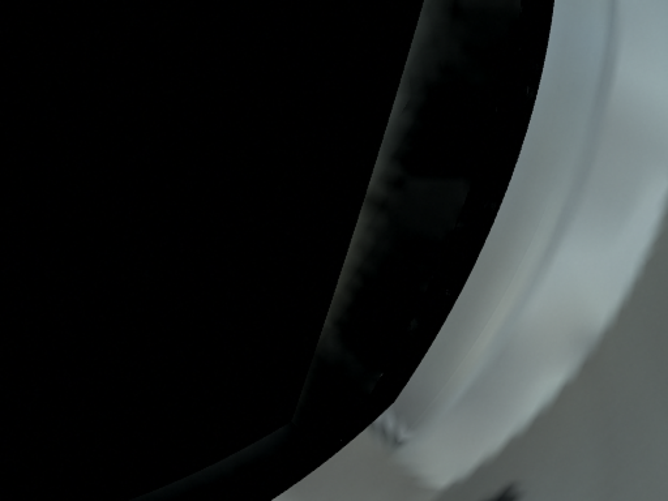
What's the 3D distance point 324,97 to point 80,390 (mm)? Answer in a sentence.

The direct distance between point 324,97 and point 80,390 works out to 489mm.

Measure the straight-line distance from point 124,399 to point 101,356. (in mm) Answer in a sentence.

From point 124,399 to point 101,356 it is 99mm.

Point 249,482 is how far from the camera (mm)? Answer in a sentence.

From the viewpoint of this photo, point 249,482 is 548mm away.

What's the distance to point 80,390 from the camera position (mm)? Answer in a sentence.

The picture puts point 80,390 at a depth of 235mm.

Can you measure point 324,234 to point 170,170 (mm)? Answer in a sentence.

The 3D distance between point 324,234 and point 170,170 comes to 263mm.

Say the depth of point 324,97. (in mm) Answer in a sentence.

Relative to the camera, point 324,97 sits at a depth of 321mm.

Point 124,399 and point 170,170: which one is nearer to the camera? Answer in a sentence.

Between point 124,399 and point 170,170, the lens is nearest to point 170,170.

camera to point 324,234 distance pls
(in mm) Answer in a sentence.

The depth of point 324,234 is 453mm.

